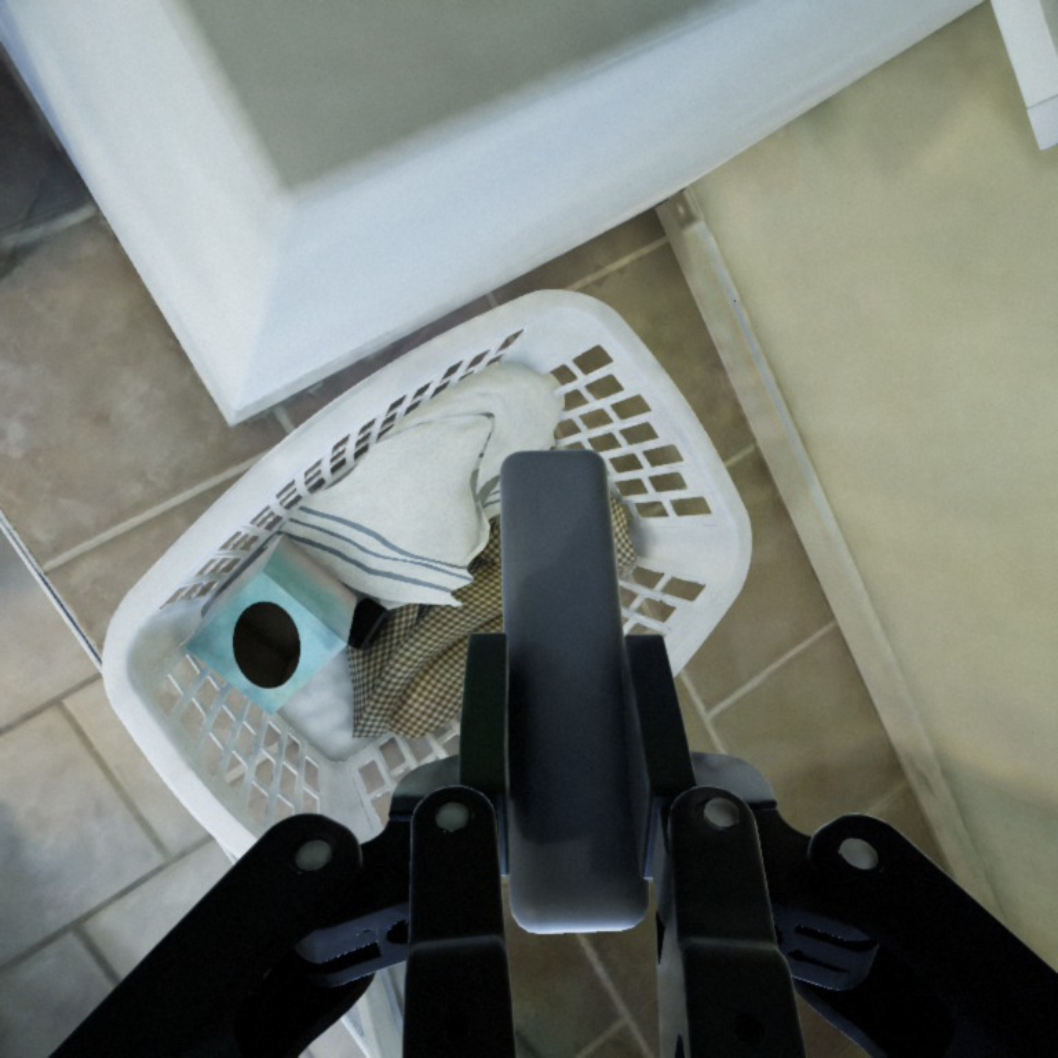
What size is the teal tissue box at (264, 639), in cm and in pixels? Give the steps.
Actual size: about 16.0 cm
Edges: (228, 681), (326, 571)
Size in pixels = sqrt((326 - 228)^2 + (681 - 571)^2) = 147 px
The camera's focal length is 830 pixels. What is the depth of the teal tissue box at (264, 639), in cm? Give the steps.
Depth = focal length * actual size / size in pixels = 830 * 16.0 / 147 = 90.3 cm
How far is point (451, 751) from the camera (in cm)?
105.1
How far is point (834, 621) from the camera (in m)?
1.245
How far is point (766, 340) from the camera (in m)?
1.064
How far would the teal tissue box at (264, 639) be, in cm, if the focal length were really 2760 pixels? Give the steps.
Depth = focal length * actual size / size in pixels = 2760 * 16.0 / 147 = 300.4 cm
